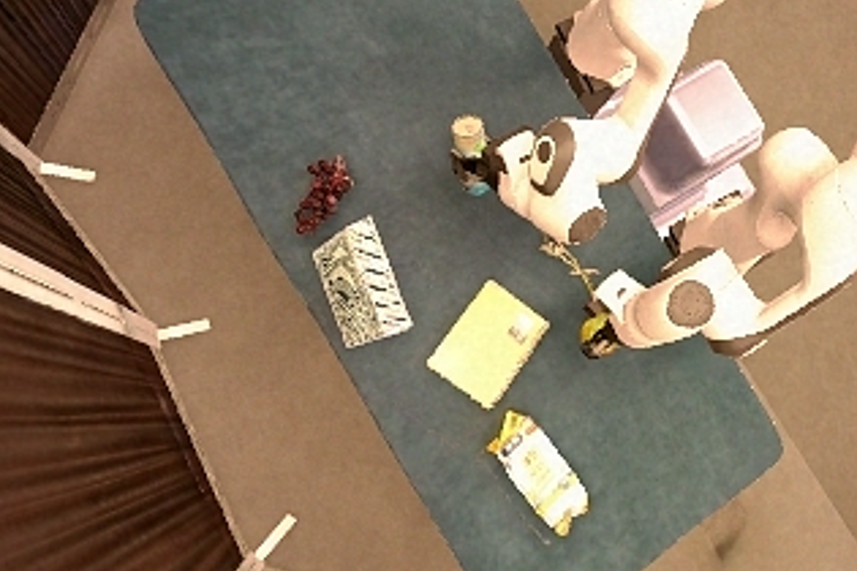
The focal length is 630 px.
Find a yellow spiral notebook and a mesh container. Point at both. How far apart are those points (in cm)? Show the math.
Yellow spiral notebook: at (482, 360), depth ≈ 120.4 cm
Mesh container: at (338, 251), depth ≈ 111.0 cm
Difference in the image plane ≈ 31.7 cm
Depth difference = 120.4 - 111.0 = 9.4 cm
Total distance = sqrt(difference in the image plane^2 + depth difference^2) = sqrt(31.7^2 + 9.4^2) = 33.1 cm
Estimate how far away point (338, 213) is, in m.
1.19
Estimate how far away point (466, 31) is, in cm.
132.3
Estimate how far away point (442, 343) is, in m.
1.19
